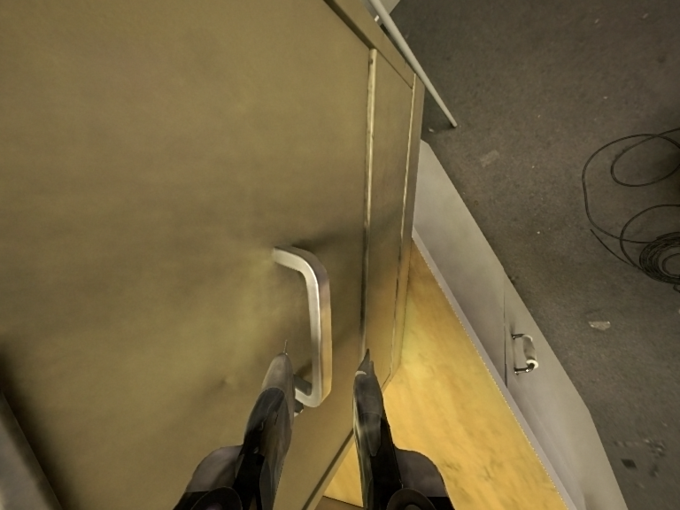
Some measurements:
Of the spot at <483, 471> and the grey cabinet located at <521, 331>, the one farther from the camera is the grey cabinet located at <521, 331>.
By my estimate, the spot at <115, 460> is 8 centimeters from the camera.
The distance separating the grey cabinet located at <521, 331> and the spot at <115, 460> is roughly 82 centimeters.
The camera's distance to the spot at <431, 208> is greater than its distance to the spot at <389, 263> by 28 centimeters.
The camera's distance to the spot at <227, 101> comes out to 9 centimeters.
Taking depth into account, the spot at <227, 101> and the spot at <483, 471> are 50 centimeters apart.
